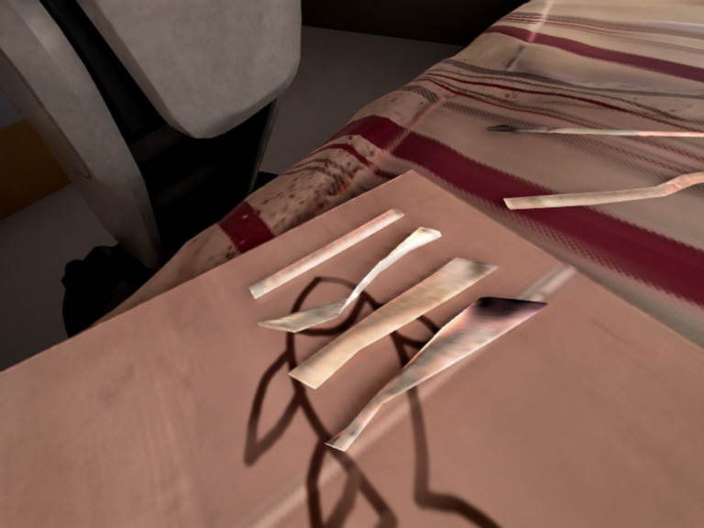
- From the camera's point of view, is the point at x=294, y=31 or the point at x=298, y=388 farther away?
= point at x=294, y=31
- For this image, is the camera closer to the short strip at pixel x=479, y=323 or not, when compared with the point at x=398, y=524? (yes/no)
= No.
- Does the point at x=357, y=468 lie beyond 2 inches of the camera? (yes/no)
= Yes.
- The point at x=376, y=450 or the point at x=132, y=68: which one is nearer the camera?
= point at x=376, y=450
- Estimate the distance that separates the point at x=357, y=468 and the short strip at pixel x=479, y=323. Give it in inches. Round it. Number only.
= 2
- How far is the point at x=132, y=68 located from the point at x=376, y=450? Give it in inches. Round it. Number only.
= 10
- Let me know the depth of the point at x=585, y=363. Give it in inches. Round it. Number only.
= 4
